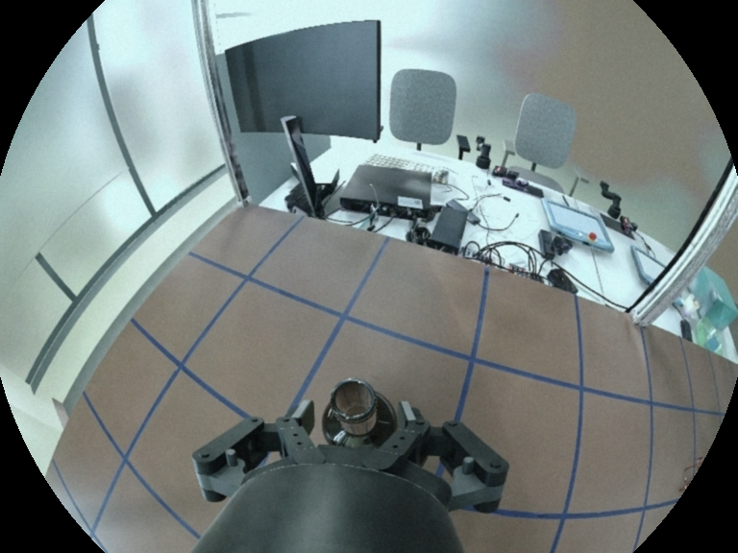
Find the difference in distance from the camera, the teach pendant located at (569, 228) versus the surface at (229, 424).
Around 409 millimetres.

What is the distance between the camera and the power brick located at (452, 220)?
Around 745 millimetres.

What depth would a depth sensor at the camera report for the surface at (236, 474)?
Around 81 millimetres.

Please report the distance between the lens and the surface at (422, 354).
Around 422 millimetres.

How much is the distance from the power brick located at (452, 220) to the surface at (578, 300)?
Around 426 millimetres.

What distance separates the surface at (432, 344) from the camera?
Around 435 millimetres.

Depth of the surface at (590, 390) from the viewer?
Around 344 millimetres.

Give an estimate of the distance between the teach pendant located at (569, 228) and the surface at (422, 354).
Around 767 millimetres.

